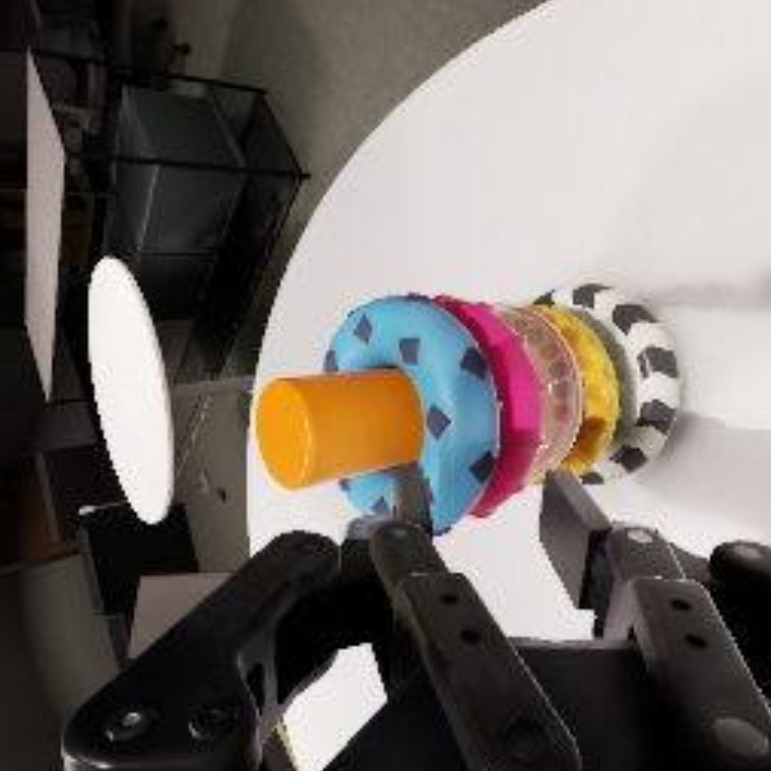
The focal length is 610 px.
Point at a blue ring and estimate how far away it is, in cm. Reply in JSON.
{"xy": [449, 373], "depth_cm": 20.8}
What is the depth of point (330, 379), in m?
0.219
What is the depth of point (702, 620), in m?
0.092
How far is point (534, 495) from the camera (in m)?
0.380
